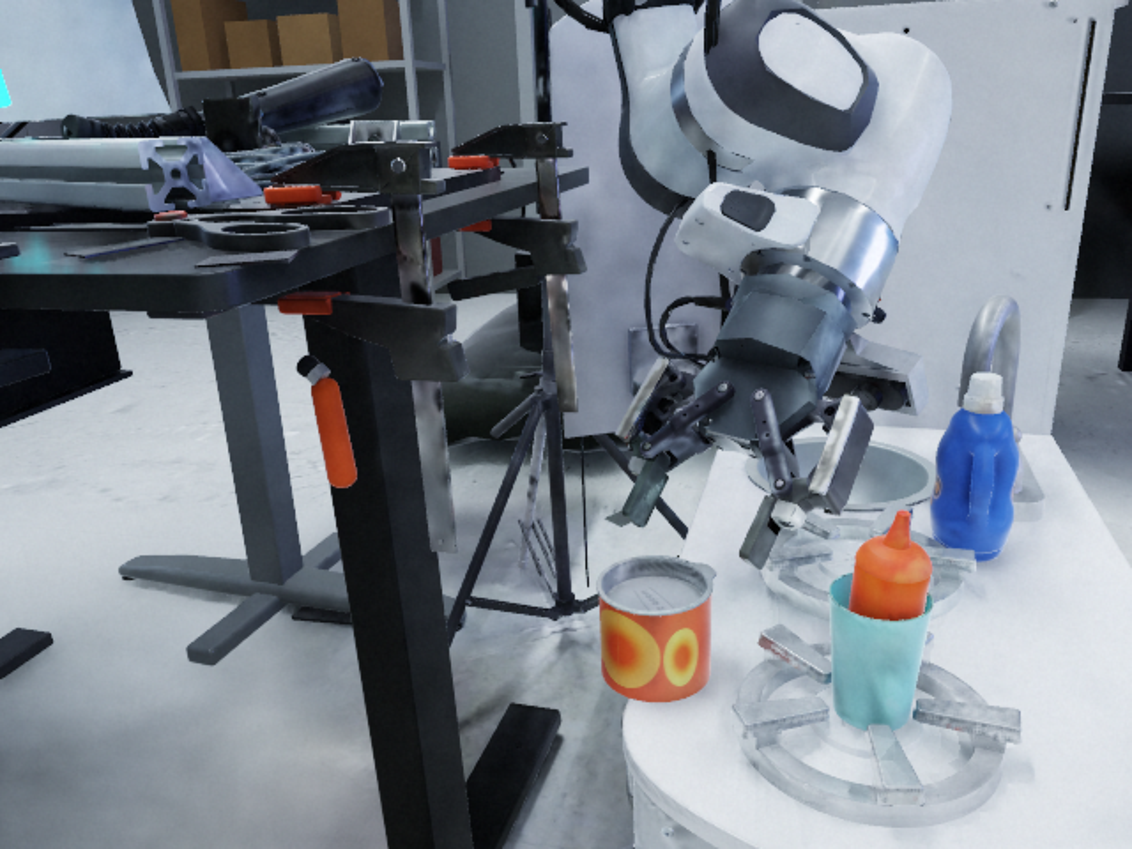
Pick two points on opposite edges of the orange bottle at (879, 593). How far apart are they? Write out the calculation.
Actual size ≈ 3.4 cm
Edge pixels: (851, 587), (924, 603)
Apparent size = sqrt((924 - 851)^2 + (603 - 587)^2) = 75 px
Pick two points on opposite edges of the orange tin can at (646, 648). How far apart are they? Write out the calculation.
Actual size ≈ 6.1 cm
Edge pixels: (601, 651), (710, 646)
Apparent size = sqrt((710 - 601)^2 + (651 - 646)^2) = 109 px
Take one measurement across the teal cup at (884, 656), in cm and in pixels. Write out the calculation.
Actual size ≈ 4.3 cm
Edge pixels: (831, 645), (921, 664)
Apparent size = sqrt((921 - 831)^2 + (664 - 645)^2) = 92 px
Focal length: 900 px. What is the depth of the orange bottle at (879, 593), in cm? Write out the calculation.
Distance from the camera = focal length * actual size / apparent size = 900 * 3.4 / 75 = 40.8 cm
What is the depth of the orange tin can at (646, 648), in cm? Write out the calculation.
Distance from the camera = focal length * actual size / apparent size = 900 * 6.1 / 109 = 50.4 cm
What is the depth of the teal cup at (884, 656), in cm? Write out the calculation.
Distance from the camera = focal length * actual size / apparent size = 900 * 4.3 / 92 = 42.1 cm
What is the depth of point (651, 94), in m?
0.607
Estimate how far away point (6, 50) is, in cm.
63.0
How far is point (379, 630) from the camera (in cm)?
74.2
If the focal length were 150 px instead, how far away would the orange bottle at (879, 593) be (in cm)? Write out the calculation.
Distance from the camera = focal length * actual size / apparent size = 150 * 3.4 / 75 = 6.8 cm
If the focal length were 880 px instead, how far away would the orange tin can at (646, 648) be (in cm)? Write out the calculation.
Distance from the camera = focal length * actual size / apparent size = 880 * 6.1 / 109 = 49.2 cm
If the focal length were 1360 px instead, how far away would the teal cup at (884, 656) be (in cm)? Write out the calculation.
Distance from the camera = focal length * actual size / apparent size = 1360 * 4.3 / 92 = 63.6 cm
